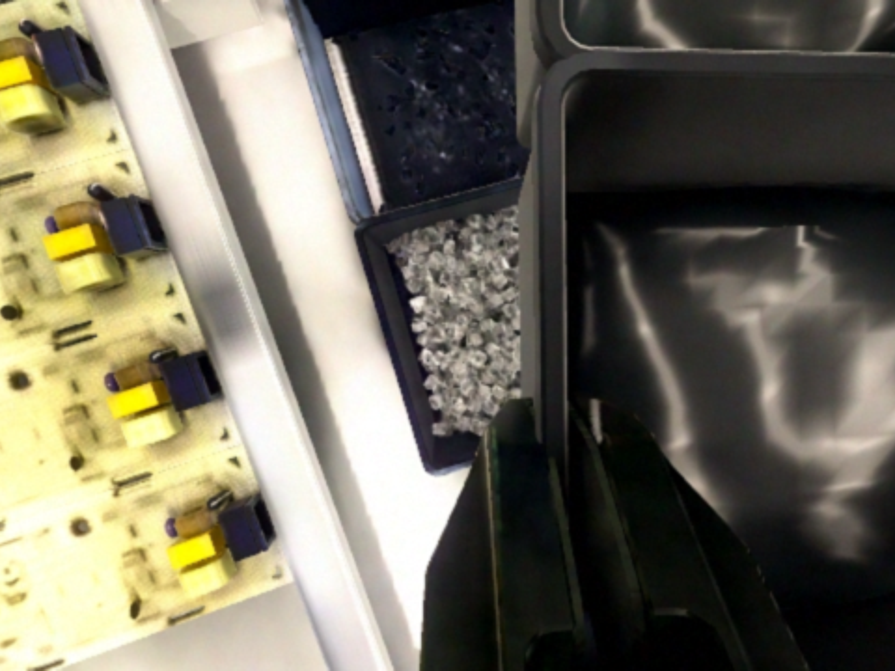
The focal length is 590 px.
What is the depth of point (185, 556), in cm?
23.7
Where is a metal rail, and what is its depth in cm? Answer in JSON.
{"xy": [185, 164], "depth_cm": 24.2}
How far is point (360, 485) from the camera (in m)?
0.321
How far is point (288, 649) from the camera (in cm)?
32.1
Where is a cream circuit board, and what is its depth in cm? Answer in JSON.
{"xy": [183, 563], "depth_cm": 23.7}
